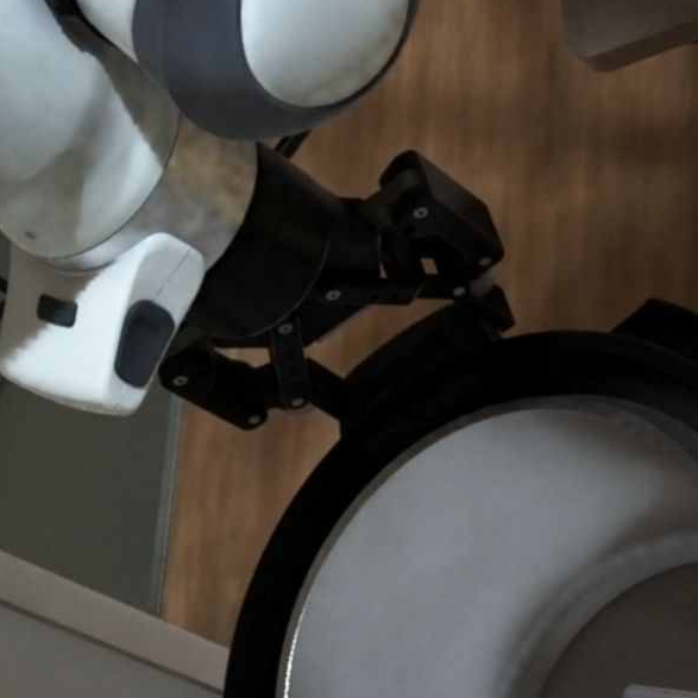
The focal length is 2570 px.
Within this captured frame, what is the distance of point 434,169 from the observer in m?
1.01

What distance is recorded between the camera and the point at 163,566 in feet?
8.05

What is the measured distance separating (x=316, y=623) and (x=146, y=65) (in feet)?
1.04

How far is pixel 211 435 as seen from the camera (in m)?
2.48

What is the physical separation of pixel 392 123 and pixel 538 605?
1374mm

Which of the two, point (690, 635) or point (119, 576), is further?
point (119, 576)

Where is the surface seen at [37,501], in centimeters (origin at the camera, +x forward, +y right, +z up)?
(259.3, -31.4, -15.3)

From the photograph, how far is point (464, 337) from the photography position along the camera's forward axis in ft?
3.47

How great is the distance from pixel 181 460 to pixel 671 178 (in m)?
0.56

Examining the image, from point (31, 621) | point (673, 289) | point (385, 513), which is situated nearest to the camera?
point (385, 513)

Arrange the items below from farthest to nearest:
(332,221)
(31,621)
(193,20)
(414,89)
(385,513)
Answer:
(414,89) → (31,621) → (385,513) → (332,221) → (193,20)

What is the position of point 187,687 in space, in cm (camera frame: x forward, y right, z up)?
(217.7, -13.7, -28.7)

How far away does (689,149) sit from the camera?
88.93 inches

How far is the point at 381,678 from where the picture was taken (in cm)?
109.5

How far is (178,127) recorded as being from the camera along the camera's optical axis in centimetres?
91.4

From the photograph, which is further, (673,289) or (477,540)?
(673,289)

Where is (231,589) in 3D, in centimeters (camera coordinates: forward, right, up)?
(239.4, -11.0, -22.4)

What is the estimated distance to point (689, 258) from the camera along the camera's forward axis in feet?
7.27

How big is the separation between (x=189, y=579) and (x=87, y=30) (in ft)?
5.19

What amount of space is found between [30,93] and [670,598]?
421 mm

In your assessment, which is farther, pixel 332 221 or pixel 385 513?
pixel 385 513

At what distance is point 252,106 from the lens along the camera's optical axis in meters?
0.81

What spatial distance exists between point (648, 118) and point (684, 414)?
1.33 meters
